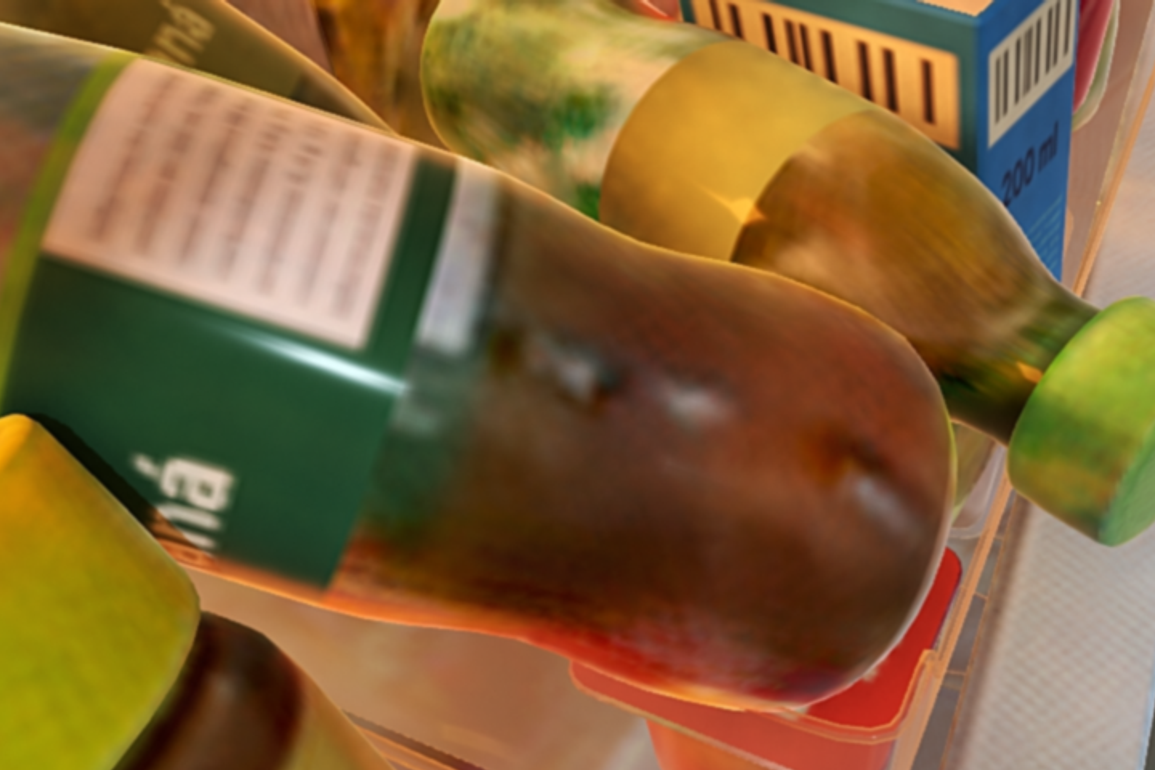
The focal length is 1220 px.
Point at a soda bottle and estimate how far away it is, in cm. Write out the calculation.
Pixel: (697, 445)
Edges: (266, 590), (412, 139)
Size in pixels = √((412 - 266)² + (590 - 139)²) = 474 px
Real size ≈ 4.8 cm
Distance from the camera = focal length · real size / size in pixels = 1220 · 4.8 / 474 = 12.4 cm
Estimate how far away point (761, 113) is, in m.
0.18
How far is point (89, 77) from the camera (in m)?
0.11
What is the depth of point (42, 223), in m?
0.11
